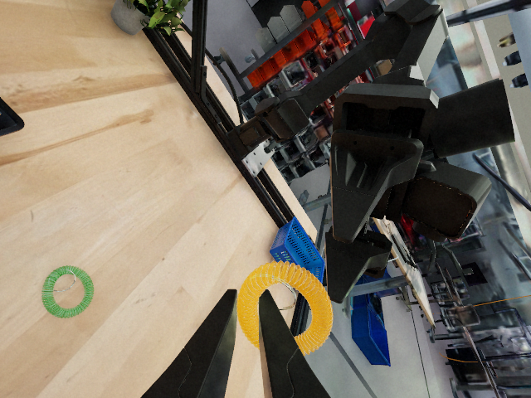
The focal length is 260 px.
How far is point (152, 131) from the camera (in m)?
0.45
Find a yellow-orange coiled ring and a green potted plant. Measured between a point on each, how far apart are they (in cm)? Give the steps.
Yellow-orange coiled ring: pixel (302, 279), depth ~ 10.2 cm
Green potted plant: pixel (138, 12), depth ~ 45.1 cm
Difference in the image plane ~ 42.0 cm
Depth difference = 45.1 - 10.2 = 34.9 cm
Straight-line distance = sqrt(difference in the image plane**2 + depth difference**2) = sqrt(42.0**2 + 34.9**2) = 54.6 cm
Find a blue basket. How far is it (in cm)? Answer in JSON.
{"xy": [279, 241], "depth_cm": 58.1}
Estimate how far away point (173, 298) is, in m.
0.36
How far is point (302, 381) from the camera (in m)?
0.07
